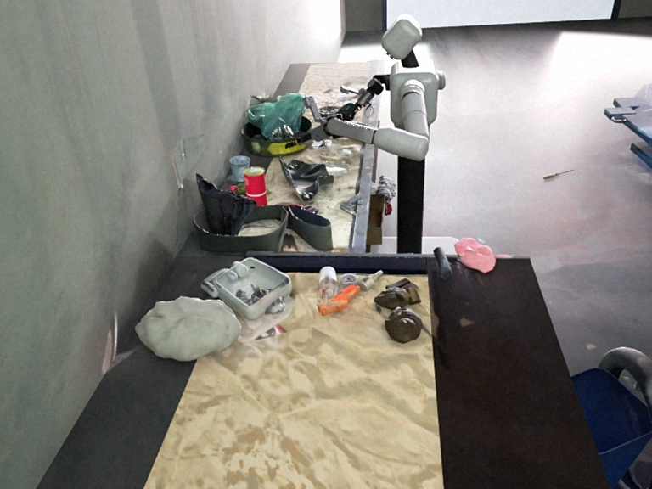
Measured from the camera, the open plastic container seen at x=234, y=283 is 1.81 meters away.
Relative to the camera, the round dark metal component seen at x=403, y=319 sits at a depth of 1.53 meters.
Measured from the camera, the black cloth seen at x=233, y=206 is 2.05 meters away.
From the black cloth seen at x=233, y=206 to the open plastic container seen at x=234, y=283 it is 0.37 meters.
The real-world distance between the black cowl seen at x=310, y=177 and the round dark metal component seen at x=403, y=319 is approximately 1.10 meters.
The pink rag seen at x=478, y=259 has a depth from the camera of 1.78 meters.
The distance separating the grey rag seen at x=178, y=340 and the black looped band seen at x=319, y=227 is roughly 0.68 meters.
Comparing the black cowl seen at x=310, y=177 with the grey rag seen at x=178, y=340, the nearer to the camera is the grey rag.
